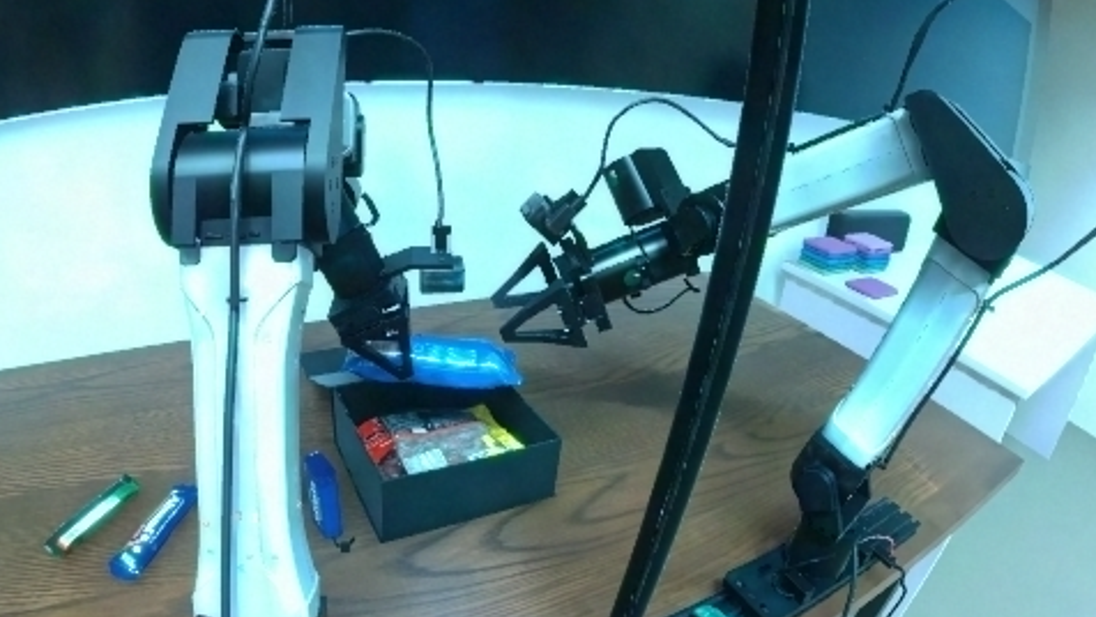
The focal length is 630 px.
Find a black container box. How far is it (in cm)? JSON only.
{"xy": [514, 482], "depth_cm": 63.3}
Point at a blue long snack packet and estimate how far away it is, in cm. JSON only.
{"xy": [454, 357], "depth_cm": 62.7}
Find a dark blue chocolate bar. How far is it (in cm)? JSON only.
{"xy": [169, 512], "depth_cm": 58.4}
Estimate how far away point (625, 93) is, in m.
1.16
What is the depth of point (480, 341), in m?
0.65
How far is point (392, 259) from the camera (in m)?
0.60
